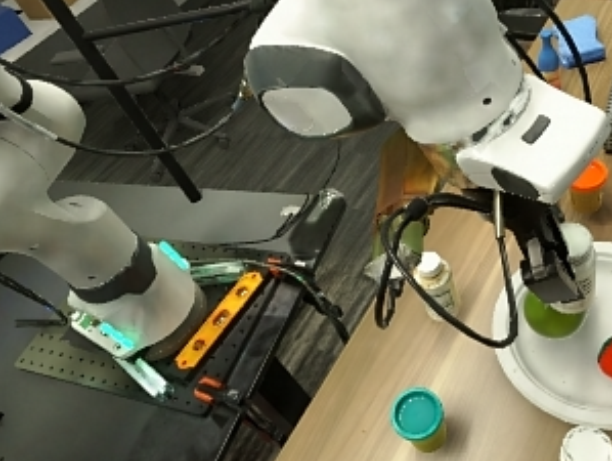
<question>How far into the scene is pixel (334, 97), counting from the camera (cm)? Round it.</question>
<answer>35 centimeters</answer>
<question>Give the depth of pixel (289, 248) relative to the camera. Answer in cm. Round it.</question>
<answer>106 centimeters</answer>
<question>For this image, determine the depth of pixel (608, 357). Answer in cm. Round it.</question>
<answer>51 centimeters</answer>
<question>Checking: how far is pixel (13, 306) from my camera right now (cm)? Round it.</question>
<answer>125 centimeters</answer>
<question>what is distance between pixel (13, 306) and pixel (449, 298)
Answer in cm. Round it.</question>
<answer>96 centimeters</answer>
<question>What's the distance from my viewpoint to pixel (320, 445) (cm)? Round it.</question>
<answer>62 centimeters</answer>
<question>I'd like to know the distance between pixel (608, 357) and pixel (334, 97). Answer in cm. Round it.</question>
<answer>38 centimeters</answer>
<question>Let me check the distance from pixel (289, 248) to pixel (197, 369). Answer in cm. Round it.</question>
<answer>26 centimeters</answer>
